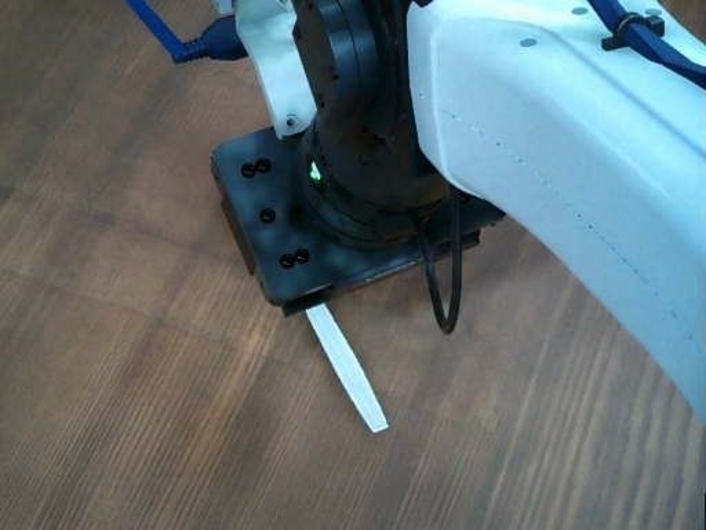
Is the spot at pixel (163,159) at a shallower depth than the spot at pixel (253,229)? Answer in JSON. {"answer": false}
Is the spot at pixel (480,180) nearer the camera than the spot at pixel (375,443) is? Answer in JSON. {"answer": true}
distance from camera to the spot at pixel (563,490) in m? Answer in JSON. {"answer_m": 0.695}
Guess how far the spot at pixel (577,119) is from the lens. In m, please. Answer in JSON. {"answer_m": 0.358}
For the log: distance between the spot at pixel (253,229) and the spot at pixel (563,490) in m? Answer in JSON. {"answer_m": 0.194}
Check whether the distance from the camera to the spot at pixel (422,271) is below 1.8 m. Answer in JSON. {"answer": true}
